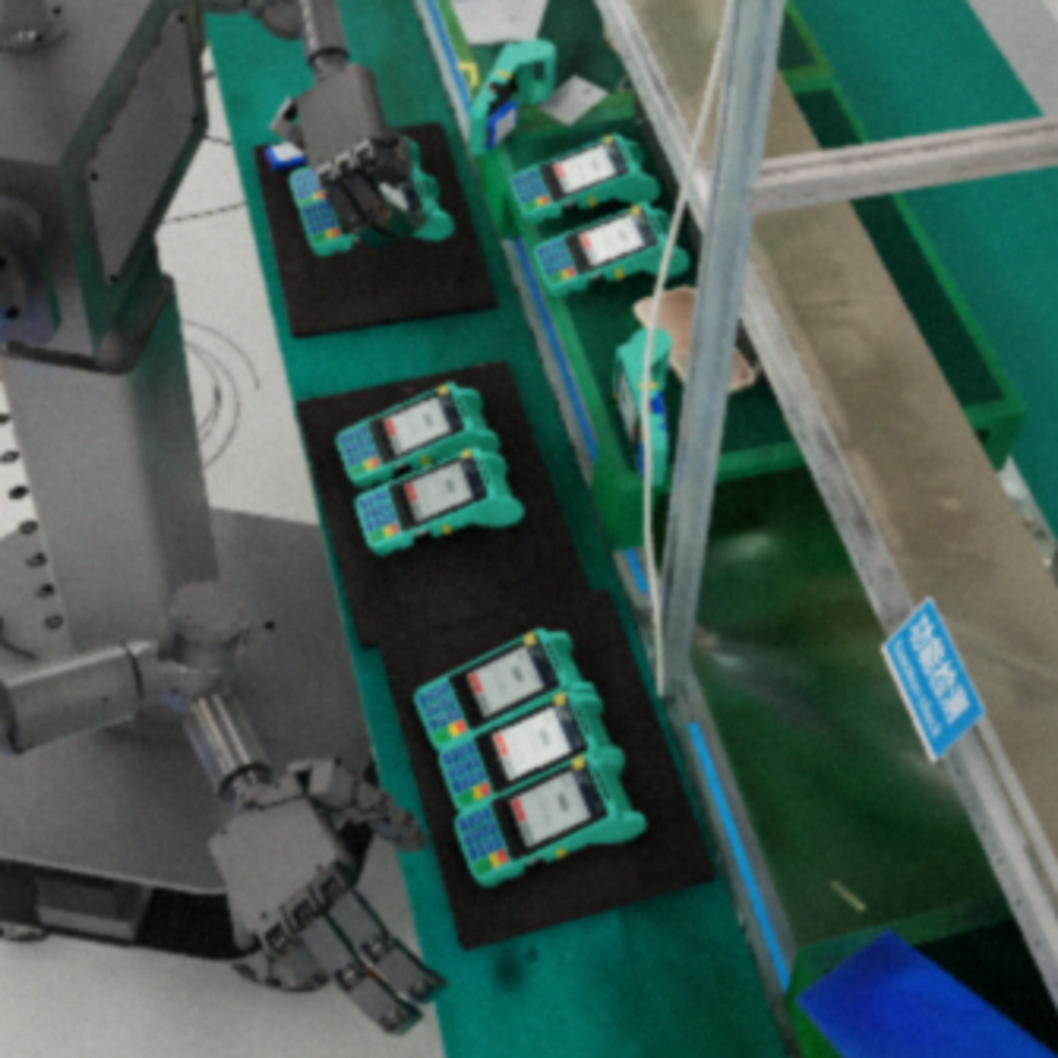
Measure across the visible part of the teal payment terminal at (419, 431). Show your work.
Real size ≈ 16.8 cm
Opposite edges: (341, 451), (479, 416)
Size in pixels = √((479 - 341)² + (451 - 416)²) = 142 px
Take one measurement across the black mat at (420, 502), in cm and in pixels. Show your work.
Real size ≈ 25.3 cm
Opposite edges: (328, 527), (546, 469)
Size in pixels = √((546 - 328)² + (527 - 469)²) = 226 px
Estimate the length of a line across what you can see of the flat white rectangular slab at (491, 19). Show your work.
Real size ≈ 11.4 cm
Opposite edges: (461, 24), (542, 11)
Size in pixels = √((542 - 461)² + (24 - 11)²) = 82 px
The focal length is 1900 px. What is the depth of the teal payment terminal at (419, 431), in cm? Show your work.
Depth = focal length · real size / size in pixels = 1900 · 16.8 / 142 = 224.8 cm
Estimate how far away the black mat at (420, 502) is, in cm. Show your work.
Depth = focal length · real size / size in pixels = 1900 · 25.3 / 226 = 212.7 cm
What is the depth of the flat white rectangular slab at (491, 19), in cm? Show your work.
Depth = focal length · real size / size in pixels = 1900 · 11.4 / 82 = 264.1 cm
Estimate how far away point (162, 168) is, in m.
1.74
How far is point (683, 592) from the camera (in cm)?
188.8
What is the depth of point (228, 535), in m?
2.46
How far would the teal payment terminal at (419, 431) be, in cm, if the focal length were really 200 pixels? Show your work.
Depth = focal length · real size / size in pixels = 200 · 16.8 / 142 = 23.7 cm
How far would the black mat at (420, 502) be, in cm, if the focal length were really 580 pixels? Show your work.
Depth = focal length · real size / size in pixels = 580 · 25.3 / 226 = 64.9 cm
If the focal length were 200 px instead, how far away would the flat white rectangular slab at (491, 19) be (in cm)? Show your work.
Depth = focal length · real size / size in pixels = 200 · 11.4 / 82 = 27.8 cm
